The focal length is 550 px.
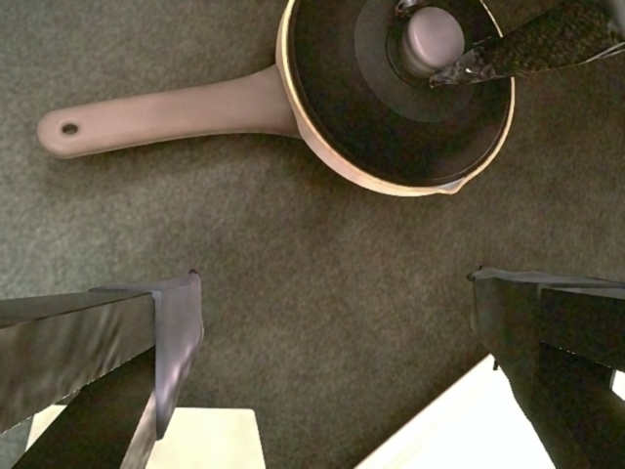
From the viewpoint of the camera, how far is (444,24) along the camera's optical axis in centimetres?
22.3

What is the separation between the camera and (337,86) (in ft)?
0.729

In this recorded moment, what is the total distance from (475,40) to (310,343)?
0.157 m

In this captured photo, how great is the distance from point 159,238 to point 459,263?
0.485 ft

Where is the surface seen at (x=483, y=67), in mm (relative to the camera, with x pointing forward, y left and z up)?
(200, -63, 61)

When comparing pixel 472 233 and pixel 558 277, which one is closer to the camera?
pixel 558 277

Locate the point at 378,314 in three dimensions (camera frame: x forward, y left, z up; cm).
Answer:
(25.7, -3.1, -3.8)

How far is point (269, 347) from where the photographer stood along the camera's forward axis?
0.237 m

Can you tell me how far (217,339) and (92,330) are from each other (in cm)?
16.7

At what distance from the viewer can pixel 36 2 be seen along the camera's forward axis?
227mm

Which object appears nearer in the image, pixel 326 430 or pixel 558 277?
pixel 558 277

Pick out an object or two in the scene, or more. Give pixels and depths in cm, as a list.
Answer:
- cream pan (265, 95): 22.5 cm

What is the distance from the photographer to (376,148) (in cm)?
22.6

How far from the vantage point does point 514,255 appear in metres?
0.290

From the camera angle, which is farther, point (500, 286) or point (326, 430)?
point (326, 430)

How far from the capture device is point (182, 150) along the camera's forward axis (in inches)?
9.36

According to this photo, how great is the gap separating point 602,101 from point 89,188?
29.6cm

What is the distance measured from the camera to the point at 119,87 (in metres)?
0.233
